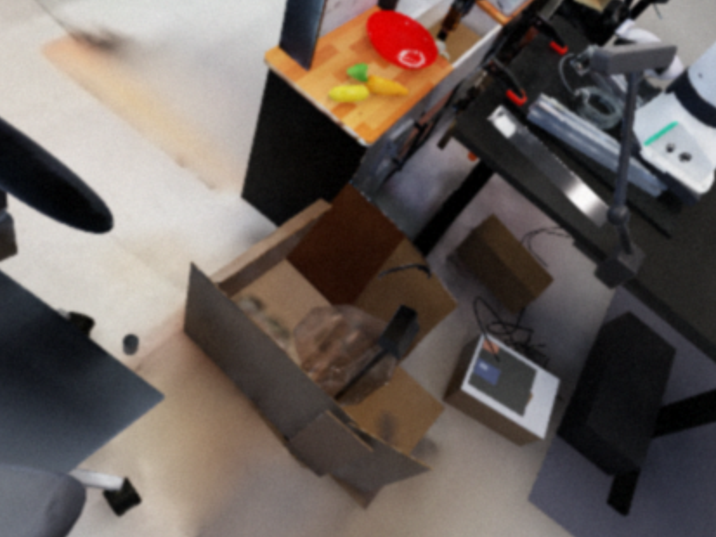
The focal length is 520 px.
From the viewpoint of this photo, the toy vegetable at pixel (375, 84) is 3.7 ft away.
Measured point to point, the red plate at pixel (389, 26) and the toy vegetable at pixel (375, 84) are 0.8 ft apart.
The depth of the spot at (288, 349) minus the depth of the spot at (129, 468) comes out to 0.7 ft.
